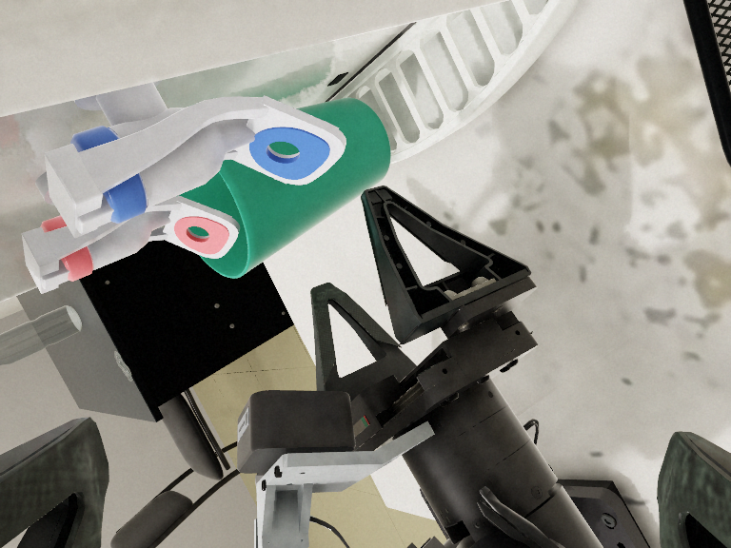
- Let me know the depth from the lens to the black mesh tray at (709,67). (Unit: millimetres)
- 197 mm
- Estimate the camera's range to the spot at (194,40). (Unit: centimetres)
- 11.6 cm
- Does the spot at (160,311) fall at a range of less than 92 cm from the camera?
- no
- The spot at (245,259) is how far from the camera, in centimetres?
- 31.7 cm
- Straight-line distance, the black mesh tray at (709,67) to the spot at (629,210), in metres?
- 0.090 m
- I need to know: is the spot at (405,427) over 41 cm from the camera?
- no
